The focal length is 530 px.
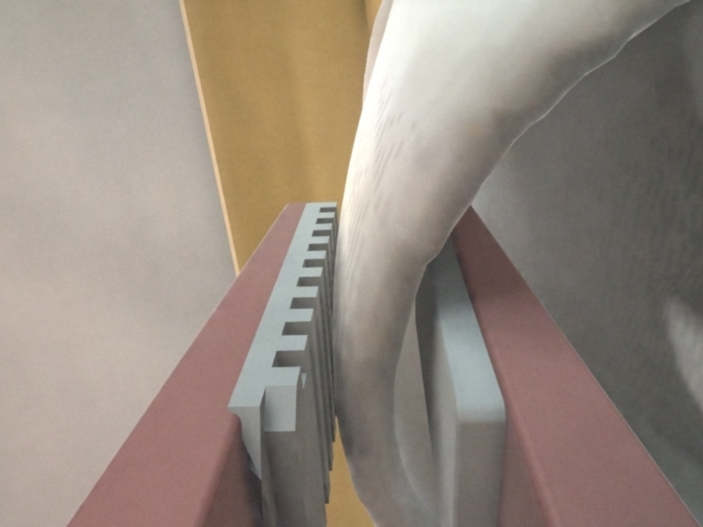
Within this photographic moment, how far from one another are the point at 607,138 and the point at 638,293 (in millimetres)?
27

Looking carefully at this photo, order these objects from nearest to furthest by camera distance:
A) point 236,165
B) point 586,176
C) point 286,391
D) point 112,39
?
point 286,391 < point 586,176 < point 236,165 < point 112,39

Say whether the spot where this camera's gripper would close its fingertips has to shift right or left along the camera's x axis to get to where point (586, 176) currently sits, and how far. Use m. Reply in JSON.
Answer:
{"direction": "right", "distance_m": 0.040}

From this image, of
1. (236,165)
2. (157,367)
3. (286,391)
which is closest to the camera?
(286,391)

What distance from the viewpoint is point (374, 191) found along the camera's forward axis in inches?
1.68

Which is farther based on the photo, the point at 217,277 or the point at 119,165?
the point at 217,277

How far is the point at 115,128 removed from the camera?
262 mm

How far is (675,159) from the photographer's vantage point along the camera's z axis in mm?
80

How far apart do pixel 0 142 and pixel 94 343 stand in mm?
105

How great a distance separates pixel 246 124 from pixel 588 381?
0.724ft

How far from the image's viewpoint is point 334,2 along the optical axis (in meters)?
0.238

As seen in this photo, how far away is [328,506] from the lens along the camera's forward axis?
281 millimetres

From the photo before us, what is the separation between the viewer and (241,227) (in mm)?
240

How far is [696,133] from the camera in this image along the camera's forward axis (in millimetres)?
76

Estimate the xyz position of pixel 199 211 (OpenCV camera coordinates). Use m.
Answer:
(-0.081, -0.028, 0.282)

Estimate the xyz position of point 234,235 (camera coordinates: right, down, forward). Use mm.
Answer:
(-53, -13, 240)

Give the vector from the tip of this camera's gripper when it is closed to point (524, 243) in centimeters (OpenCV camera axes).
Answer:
(3.5, -0.5, 4.4)

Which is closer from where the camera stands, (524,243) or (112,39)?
(524,243)

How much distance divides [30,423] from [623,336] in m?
0.281

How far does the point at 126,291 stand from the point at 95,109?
9.1cm

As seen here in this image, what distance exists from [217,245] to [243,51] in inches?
4.14

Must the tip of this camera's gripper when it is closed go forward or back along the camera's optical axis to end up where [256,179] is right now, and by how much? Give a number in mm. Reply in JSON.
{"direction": "forward", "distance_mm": 166}

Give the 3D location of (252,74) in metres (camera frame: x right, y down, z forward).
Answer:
(-0.043, -0.083, 0.231)

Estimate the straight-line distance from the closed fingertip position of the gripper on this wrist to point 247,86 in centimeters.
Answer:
18.3

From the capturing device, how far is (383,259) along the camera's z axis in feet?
0.132

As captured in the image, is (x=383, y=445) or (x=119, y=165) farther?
(x=119, y=165)

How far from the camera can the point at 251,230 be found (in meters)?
0.242
